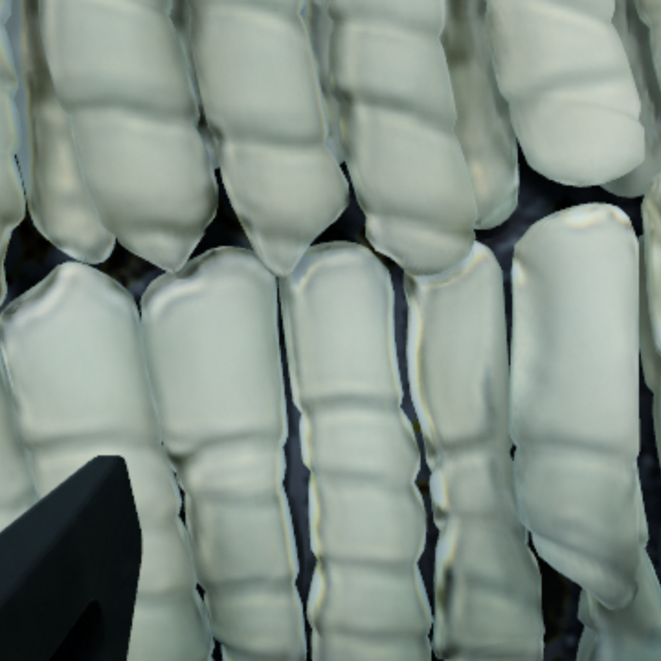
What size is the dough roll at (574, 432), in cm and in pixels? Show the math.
Physical size ≈ 6.2 cm
Edge pixels: (573, 205), (575, 581)
Size in the image = √((575 - 573)² + (581 - 205)²) = 376 px
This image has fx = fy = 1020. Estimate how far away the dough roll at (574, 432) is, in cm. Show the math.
Depth = focal length · physical size / size in the image = 1020 · 6.2 / 376 = 16.8 cm
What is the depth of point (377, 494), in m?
0.180
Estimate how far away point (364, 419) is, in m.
0.181
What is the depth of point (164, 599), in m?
0.177
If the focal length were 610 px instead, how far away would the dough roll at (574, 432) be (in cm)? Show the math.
Depth = focal length · physical size / size in the image = 610 · 6.2 / 376 = 10.1 cm
